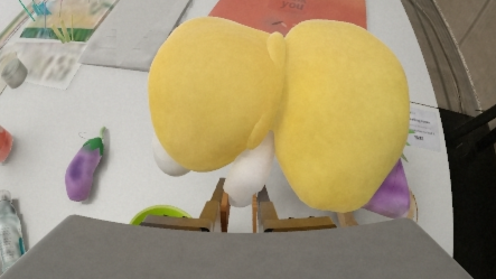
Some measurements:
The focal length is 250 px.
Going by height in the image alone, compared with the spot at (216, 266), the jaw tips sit higher.
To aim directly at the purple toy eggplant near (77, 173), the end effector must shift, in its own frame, down.
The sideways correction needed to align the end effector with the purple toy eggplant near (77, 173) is 22 centimeters to the left.
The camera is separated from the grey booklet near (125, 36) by 44 centimeters.
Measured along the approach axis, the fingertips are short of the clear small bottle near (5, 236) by 3 centimeters.
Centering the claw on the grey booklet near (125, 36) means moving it 23 centimeters to the left and 15 centimeters up.
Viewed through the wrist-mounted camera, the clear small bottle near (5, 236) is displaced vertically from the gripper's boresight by 13 centimeters down.
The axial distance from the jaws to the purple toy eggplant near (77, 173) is 11 centimeters.
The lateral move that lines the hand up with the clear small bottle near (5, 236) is 33 centimeters to the left.
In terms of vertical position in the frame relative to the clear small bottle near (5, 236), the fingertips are further up.
